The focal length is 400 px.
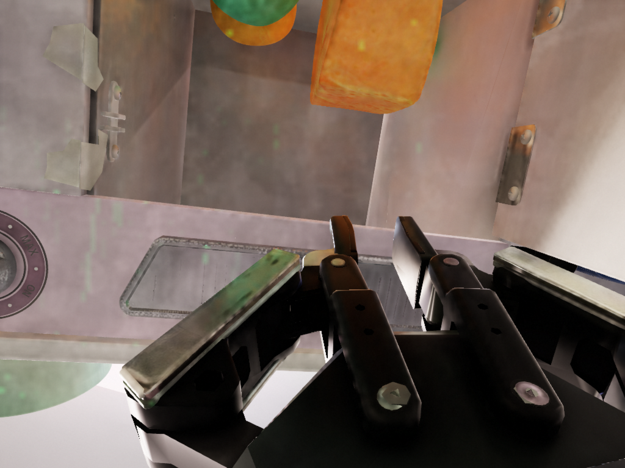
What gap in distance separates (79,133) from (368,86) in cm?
15.5

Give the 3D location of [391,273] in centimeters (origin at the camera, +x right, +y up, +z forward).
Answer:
(4.6, -2.3, 23.5)

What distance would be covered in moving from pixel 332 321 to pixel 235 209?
1.359ft

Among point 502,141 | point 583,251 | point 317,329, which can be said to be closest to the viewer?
point 317,329

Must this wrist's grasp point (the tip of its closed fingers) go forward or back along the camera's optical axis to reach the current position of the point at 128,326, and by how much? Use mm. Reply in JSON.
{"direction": "forward", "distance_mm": 48}

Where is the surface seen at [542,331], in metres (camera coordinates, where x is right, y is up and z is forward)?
(0.067, -0.028, 0.117)

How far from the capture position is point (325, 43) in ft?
0.787

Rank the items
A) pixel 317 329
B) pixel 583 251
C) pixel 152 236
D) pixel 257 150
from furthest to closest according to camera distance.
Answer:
1. pixel 257 150
2. pixel 152 236
3. pixel 583 251
4. pixel 317 329

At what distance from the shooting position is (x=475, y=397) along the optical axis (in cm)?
8.1

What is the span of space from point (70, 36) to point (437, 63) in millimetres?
298

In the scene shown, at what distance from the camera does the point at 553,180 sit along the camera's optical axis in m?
0.198

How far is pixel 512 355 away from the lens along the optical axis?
0.084 meters

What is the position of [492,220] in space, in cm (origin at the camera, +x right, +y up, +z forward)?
(11.8, 0.9, 26.3)

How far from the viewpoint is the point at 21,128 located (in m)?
0.193

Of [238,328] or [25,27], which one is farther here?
[25,27]

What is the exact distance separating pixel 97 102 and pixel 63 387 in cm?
21.6

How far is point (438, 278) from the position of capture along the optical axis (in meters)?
0.120

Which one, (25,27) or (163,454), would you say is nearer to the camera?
(163,454)

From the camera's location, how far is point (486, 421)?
0.249 feet

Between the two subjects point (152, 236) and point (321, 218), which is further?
point (321, 218)

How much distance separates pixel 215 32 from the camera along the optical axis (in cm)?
45.9

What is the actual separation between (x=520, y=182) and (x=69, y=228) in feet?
0.791

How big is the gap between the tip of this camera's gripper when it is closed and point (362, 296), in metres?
0.073

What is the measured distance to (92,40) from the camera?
192mm

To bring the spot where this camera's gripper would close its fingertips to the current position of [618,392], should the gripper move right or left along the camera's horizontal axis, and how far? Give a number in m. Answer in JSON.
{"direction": "right", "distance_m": 0.046}

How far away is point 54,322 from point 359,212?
0.379m

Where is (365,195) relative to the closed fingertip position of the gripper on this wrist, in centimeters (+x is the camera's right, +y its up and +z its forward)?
(4.5, 5.1, 35.2)
